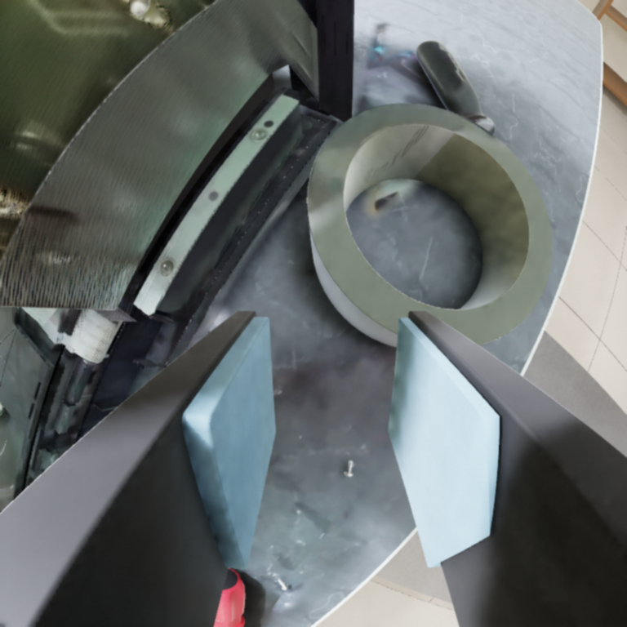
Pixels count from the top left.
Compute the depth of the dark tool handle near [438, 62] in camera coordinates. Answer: 16.8 cm
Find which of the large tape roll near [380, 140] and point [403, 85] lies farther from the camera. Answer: Point [403, 85]
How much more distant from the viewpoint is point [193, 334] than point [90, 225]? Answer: 7.9 cm
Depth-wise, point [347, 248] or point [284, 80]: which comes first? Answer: Point [347, 248]
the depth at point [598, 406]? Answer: 44.6 cm
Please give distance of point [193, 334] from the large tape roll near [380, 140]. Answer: 13.1 cm
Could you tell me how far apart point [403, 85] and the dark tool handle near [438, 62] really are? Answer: 3.4 cm
